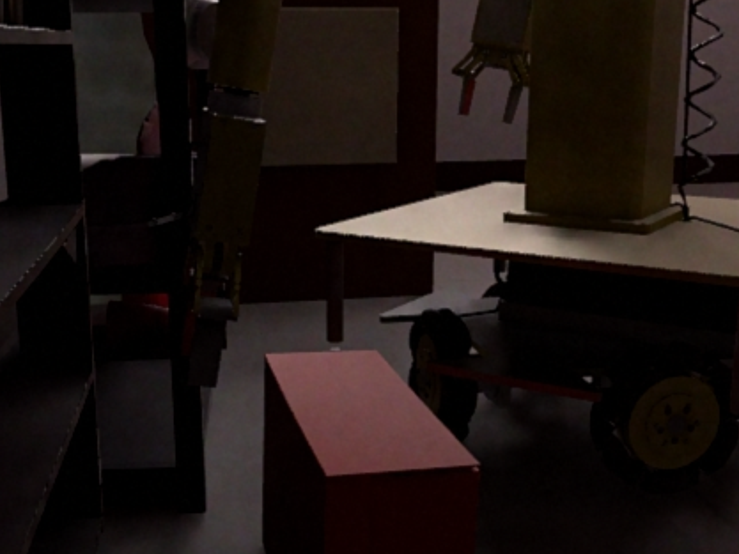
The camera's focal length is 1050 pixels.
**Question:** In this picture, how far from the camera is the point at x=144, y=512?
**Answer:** Around 112 cm.

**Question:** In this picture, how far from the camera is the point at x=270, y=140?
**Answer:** Around 198 cm.

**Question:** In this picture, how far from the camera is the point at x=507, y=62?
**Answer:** Around 164 cm.

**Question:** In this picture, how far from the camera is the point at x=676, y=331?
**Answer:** Around 123 cm.

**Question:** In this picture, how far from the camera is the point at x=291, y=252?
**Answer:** Around 203 cm.

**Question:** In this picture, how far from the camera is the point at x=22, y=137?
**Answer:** Around 98 cm.

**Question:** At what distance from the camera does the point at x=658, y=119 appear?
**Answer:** Around 122 cm.

